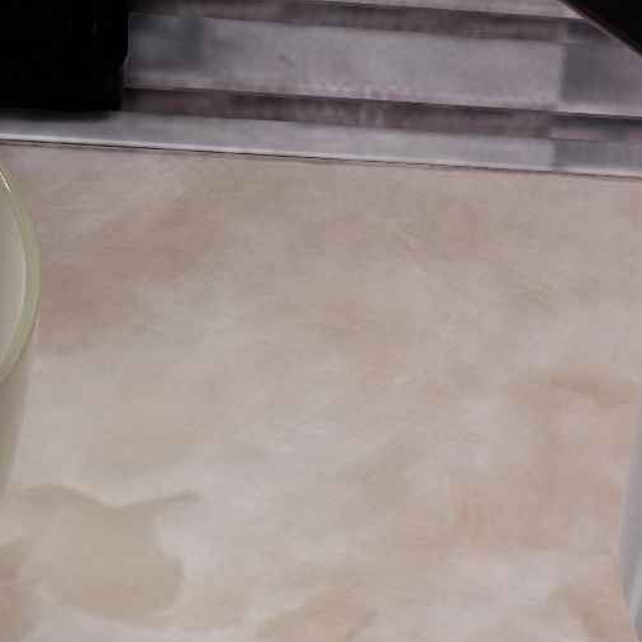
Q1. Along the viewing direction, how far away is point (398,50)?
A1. 47.7 cm

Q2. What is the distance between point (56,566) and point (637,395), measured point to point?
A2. 12.5 cm

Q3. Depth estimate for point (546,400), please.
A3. 42.3 cm

